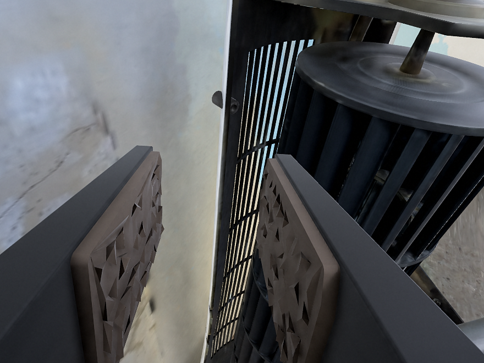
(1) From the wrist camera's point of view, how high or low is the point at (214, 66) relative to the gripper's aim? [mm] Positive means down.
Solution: -29
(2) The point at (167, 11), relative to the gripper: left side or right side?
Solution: left
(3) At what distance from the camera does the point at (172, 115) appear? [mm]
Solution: 278
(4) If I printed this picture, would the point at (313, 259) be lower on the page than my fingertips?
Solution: yes
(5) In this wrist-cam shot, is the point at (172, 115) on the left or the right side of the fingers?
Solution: left
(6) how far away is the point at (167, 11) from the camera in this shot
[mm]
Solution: 226
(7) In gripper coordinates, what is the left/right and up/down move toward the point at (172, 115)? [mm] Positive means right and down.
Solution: [-41, 12]
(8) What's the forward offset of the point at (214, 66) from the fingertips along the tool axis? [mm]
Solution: 260
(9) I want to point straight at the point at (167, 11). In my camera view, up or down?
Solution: up
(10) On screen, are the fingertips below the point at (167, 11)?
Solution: yes
